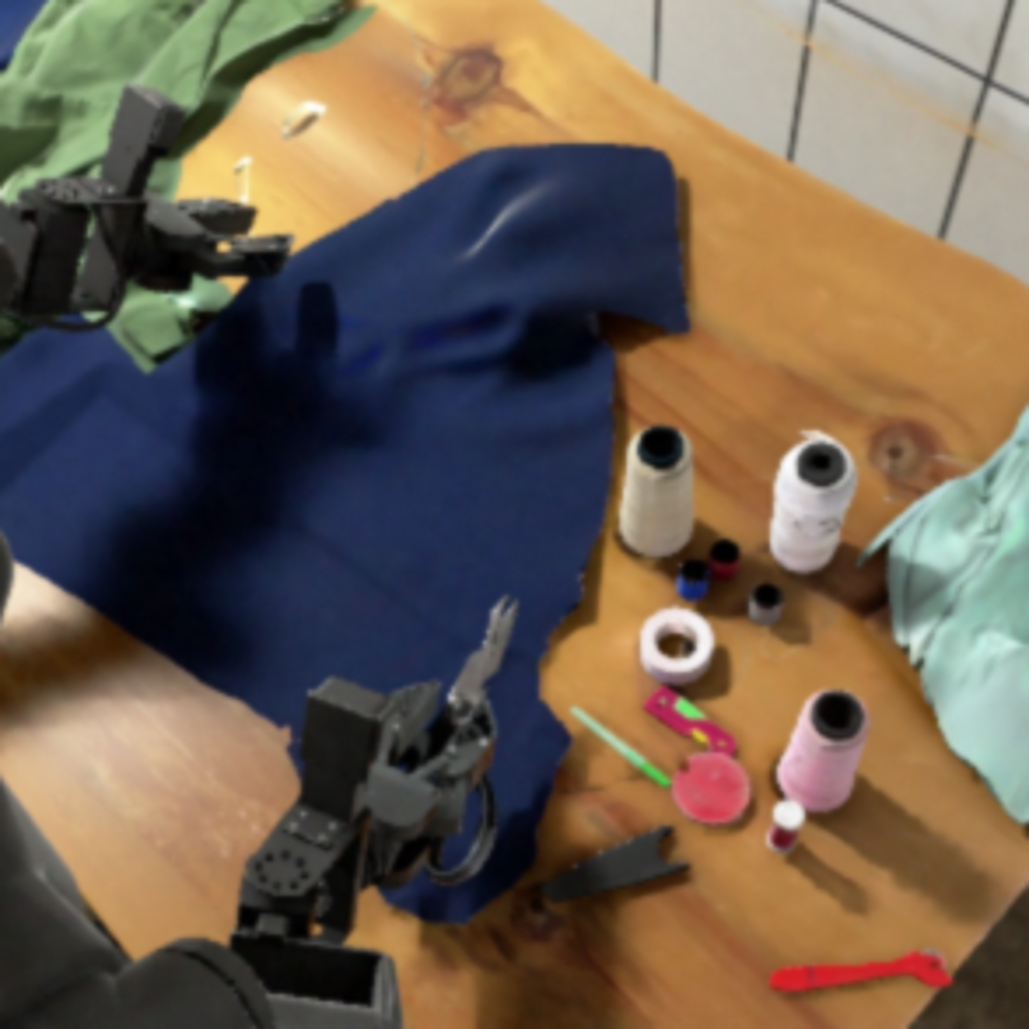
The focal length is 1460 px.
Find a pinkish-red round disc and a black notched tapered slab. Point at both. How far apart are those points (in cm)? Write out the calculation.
Pinkish-red round disc: pixel (705, 803), depth ≈ 105.4 cm
Black notched tapered slab: pixel (603, 866), depth ≈ 104.2 cm
Difference across the image ≈ 8.7 cm
Depth difference = 105.4 − 104.2 = 1.2 cm
Distance = √(difference across the image² + depth difference²) = √(8.7² + 1.2²) = 8.8 cm
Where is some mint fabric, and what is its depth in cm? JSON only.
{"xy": [960, 582], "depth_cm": 108.8}
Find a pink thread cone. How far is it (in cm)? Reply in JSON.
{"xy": [827, 712], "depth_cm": 97.6}
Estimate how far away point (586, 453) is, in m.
1.20
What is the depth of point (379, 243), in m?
1.31
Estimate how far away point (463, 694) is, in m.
1.03
